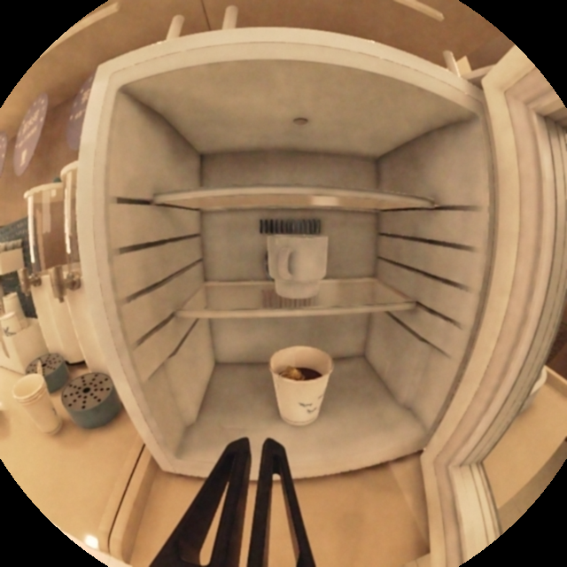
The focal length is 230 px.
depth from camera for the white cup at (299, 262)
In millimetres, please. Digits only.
250
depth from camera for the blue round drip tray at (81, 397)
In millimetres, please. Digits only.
250
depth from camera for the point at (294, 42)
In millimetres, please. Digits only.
99
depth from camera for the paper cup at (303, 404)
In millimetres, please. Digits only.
238
